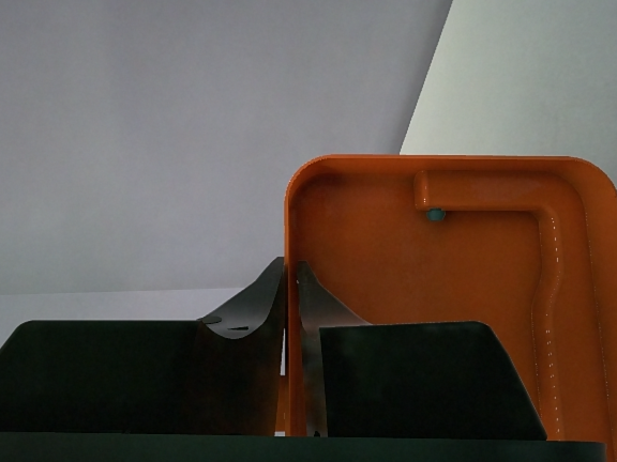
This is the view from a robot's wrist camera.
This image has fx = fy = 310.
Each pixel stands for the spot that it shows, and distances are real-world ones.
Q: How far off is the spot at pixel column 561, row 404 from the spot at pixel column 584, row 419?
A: 12 mm
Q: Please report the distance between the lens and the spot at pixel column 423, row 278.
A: 163 mm
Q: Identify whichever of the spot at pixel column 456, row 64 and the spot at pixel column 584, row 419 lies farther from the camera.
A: the spot at pixel column 456, row 64
